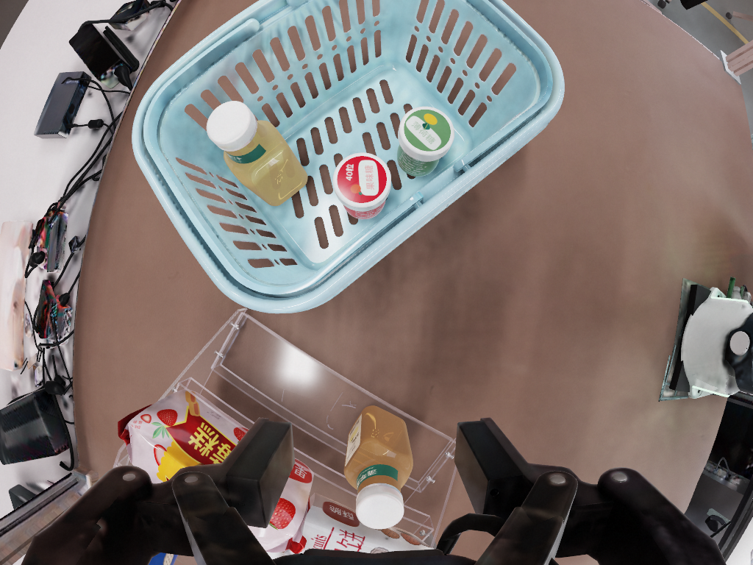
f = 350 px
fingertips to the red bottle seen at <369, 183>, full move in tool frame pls 6 millimeters left, then 156 millimeters up, then 171 millimeters forward
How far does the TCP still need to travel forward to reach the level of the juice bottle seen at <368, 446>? 153 millimeters
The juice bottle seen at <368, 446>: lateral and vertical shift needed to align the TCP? 6 millimeters left, then 87 millimeters down
